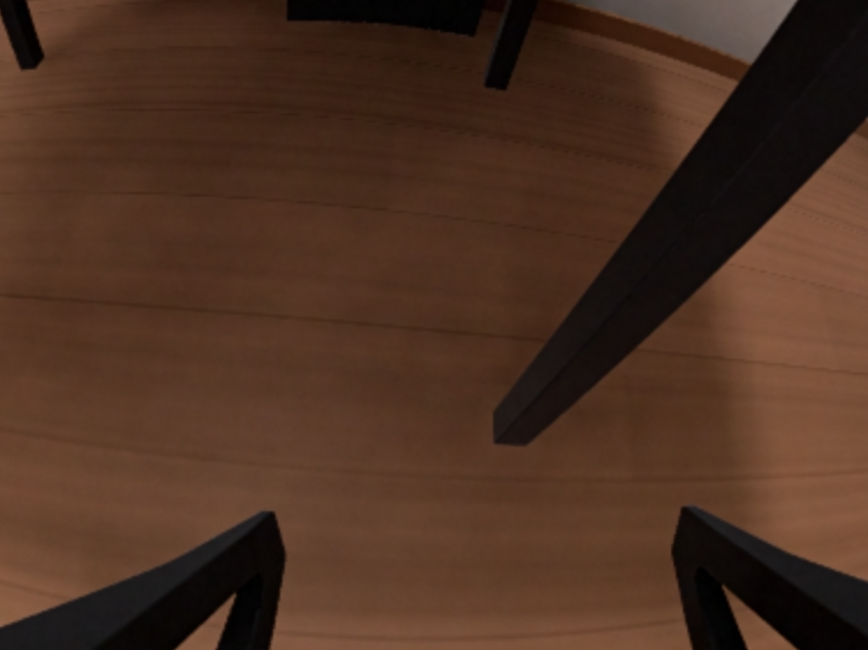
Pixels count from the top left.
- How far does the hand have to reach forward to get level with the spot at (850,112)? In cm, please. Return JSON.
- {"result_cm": 12.9}
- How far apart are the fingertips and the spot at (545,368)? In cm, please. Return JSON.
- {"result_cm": 39.1}
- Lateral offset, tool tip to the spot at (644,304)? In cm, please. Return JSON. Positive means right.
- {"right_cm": 11.4}
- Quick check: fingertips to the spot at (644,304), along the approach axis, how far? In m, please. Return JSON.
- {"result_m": 0.249}
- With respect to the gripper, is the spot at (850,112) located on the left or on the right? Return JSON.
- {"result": "right"}
